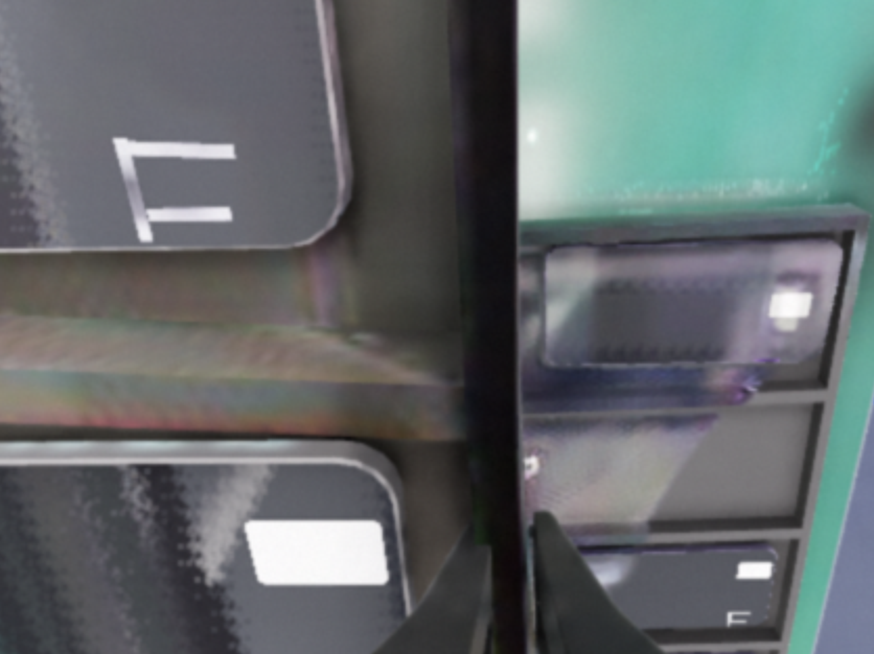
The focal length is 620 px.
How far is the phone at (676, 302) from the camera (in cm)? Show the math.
Real span ≈ 16.2 cm
Opposite edges: (545, 305), (833, 299)
Apparent span = √((833 - 545)² + (305 - 299)²) = 288 px
Depth = focal length · real span / apparent span = 620 · 16.2 / 288 = 34.9 cm
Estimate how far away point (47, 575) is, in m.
0.109
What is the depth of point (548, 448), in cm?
40.4
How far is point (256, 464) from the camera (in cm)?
9.8
